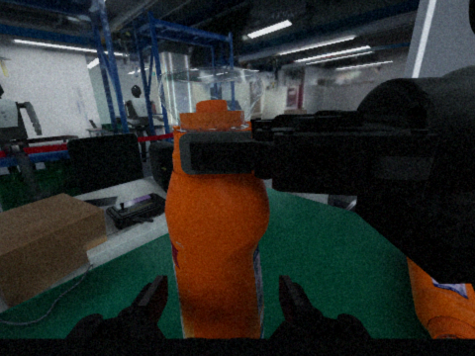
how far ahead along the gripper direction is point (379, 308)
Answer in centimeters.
21.4 centimeters

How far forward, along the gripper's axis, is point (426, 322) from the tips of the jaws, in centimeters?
15.6 centimeters

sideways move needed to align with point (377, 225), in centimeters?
12.7 centimeters right

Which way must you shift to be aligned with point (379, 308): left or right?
right

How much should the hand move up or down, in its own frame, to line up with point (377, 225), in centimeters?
4.3 centimeters up

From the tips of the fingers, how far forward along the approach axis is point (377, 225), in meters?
0.010 meters

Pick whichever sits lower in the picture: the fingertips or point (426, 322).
point (426, 322)

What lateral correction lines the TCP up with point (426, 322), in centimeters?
31.4 centimeters right

